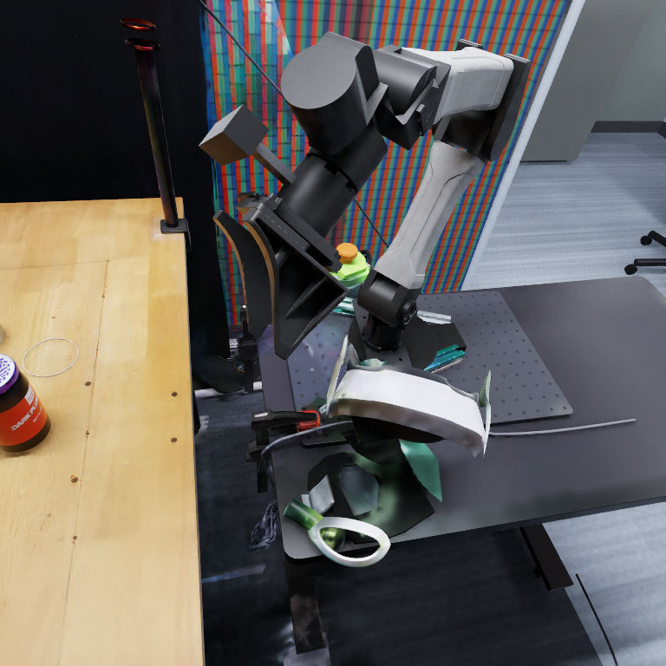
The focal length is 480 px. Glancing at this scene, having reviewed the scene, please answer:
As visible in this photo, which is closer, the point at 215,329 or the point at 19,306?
the point at 19,306

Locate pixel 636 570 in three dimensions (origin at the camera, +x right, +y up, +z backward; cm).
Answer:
(93.8, -73.4, -148.8)

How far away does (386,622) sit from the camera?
132.1 centimetres

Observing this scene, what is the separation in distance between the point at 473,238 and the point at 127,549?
1.551 metres

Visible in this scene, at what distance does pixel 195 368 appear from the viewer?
1.727m

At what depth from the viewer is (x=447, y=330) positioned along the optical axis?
2.829 ft

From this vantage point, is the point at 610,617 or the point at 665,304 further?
the point at 610,617

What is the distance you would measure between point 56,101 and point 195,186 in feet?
1.185

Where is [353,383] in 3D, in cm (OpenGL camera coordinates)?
(2.3, -5.8, -54.6)

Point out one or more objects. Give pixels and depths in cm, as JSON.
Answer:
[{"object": "curved white band", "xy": [401, 391], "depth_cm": 52.3}]

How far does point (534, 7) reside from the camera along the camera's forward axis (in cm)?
125.0

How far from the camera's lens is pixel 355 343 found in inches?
31.98

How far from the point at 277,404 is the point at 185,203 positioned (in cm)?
78.2

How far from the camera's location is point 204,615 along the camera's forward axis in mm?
1289

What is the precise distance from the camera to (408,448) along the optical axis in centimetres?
68.8

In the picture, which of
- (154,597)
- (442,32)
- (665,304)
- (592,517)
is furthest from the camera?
(592,517)

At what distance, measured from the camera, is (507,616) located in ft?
4.469

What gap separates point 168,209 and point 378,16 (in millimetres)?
714
